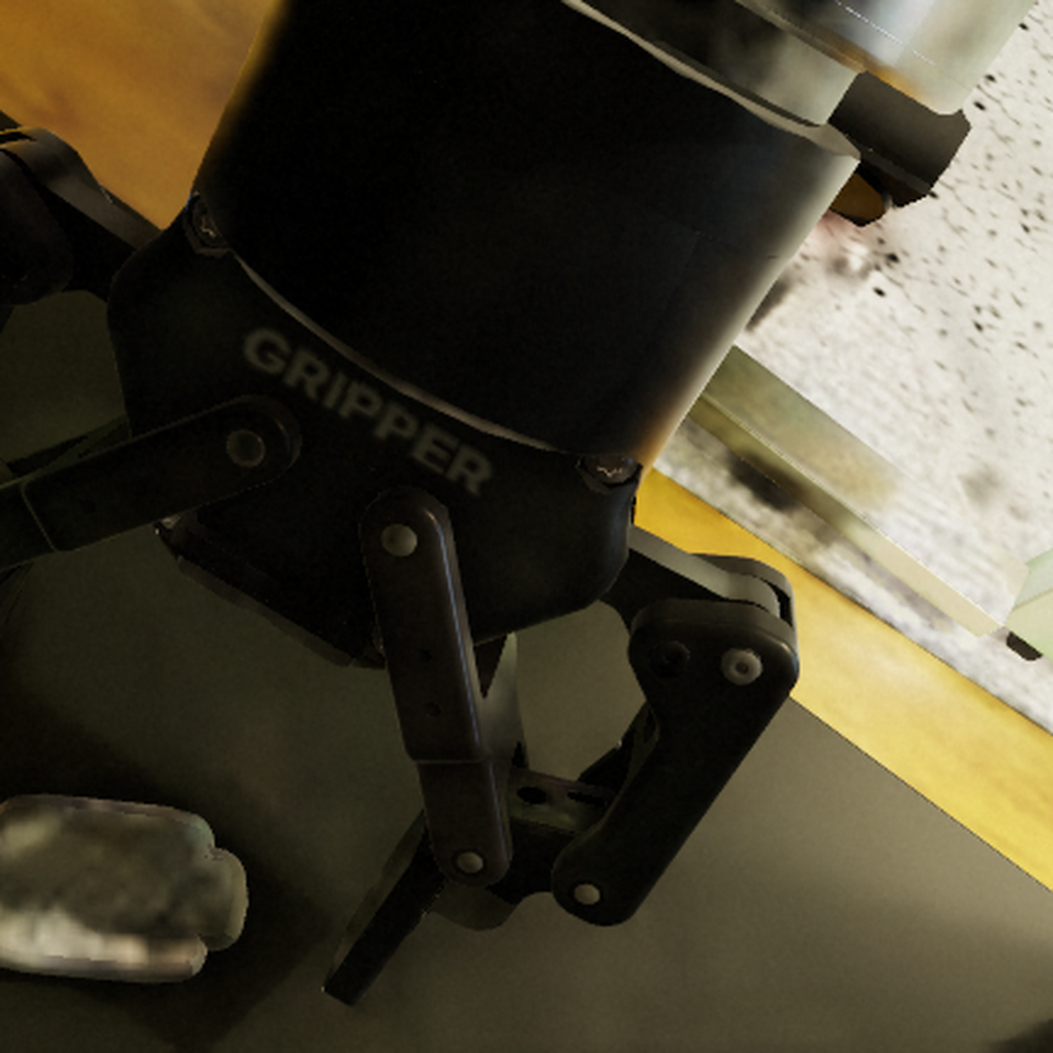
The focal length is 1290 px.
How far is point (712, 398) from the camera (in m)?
1.132
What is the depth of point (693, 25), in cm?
13.5
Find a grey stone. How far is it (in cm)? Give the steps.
Position in the image: (93, 915)
Edge pixels: (89, 977), (105, 799)
Span in the image = √((105 - 89)² + (977 - 799)²) = 179 px
Physical span ≈ 3.2 cm
Depth = focal length × physical span / span in the image = 1290 × 3.2 / 179 = 23.1 cm
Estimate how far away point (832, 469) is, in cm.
113.7
